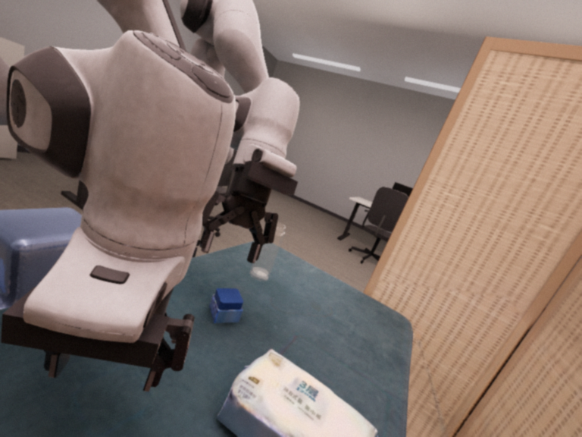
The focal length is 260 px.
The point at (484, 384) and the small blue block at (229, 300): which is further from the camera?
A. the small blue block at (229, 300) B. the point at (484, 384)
B
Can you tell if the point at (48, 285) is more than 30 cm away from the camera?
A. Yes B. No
B
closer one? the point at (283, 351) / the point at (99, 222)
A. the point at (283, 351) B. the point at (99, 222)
B
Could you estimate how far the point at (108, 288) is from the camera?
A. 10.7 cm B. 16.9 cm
B
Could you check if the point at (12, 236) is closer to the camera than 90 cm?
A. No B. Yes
B
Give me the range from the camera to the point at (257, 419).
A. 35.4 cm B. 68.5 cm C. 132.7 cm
A
